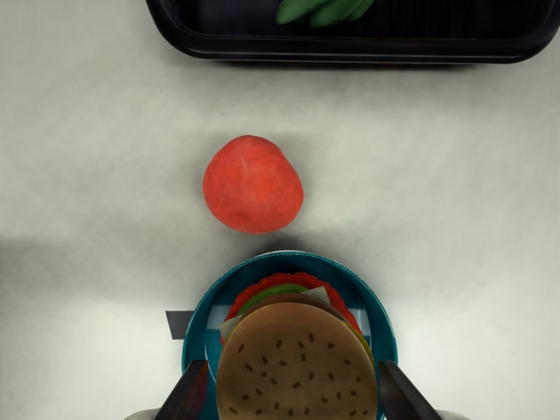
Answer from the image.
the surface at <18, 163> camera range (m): 0.15
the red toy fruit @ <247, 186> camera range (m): 0.10
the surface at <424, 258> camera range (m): 0.15
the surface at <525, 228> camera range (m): 0.15
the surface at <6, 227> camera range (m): 0.15
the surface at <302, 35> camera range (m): 0.16
